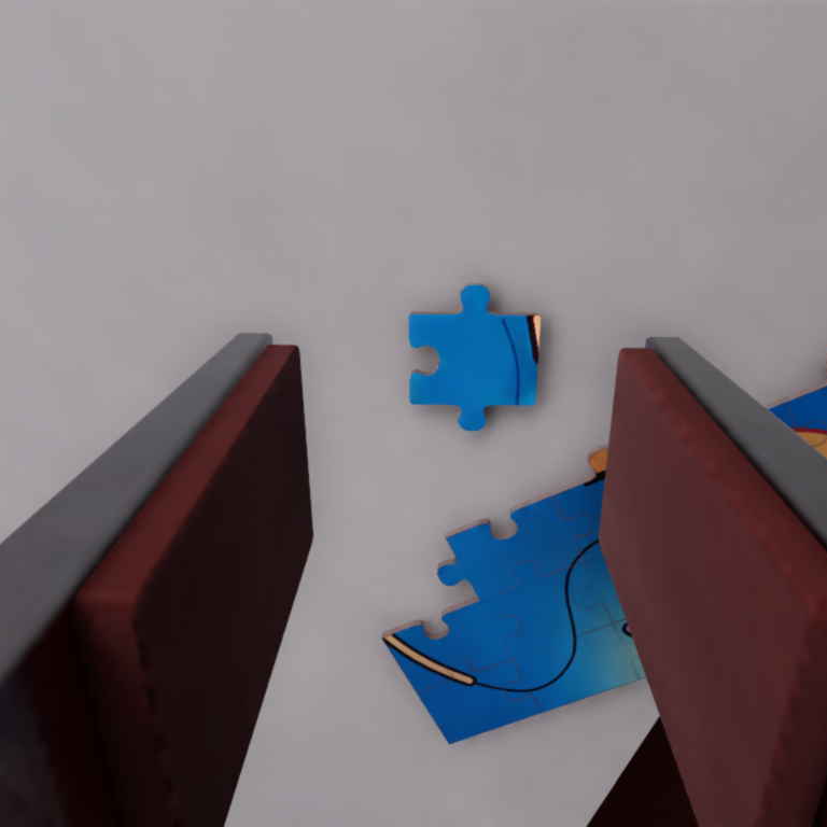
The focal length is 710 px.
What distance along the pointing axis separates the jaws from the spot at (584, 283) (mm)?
39 mm ahead.

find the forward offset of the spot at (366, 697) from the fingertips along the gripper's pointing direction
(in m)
About 0.039 m along the axis.

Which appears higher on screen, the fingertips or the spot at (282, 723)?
The fingertips are higher in the picture.

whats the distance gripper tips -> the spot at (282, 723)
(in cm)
9.6 cm, roughly.

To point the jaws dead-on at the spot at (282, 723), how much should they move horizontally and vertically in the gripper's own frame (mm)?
The gripper should go 34 mm left and 81 mm down.

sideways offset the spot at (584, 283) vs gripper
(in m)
Something like 0.020 m right.

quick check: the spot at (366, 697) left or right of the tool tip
Left, that's it.

